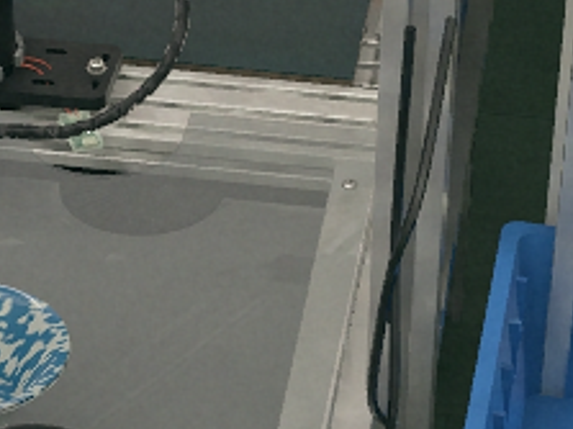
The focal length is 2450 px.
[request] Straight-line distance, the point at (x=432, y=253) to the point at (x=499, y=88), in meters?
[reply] 1.77 m
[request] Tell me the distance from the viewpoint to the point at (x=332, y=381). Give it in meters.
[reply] 1.46 m
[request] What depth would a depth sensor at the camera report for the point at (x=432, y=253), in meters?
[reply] 1.40 m
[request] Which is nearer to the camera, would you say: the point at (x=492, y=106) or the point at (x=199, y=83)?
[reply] the point at (x=199, y=83)
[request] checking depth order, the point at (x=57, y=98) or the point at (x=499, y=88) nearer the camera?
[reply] the point at (x=57, y=98)
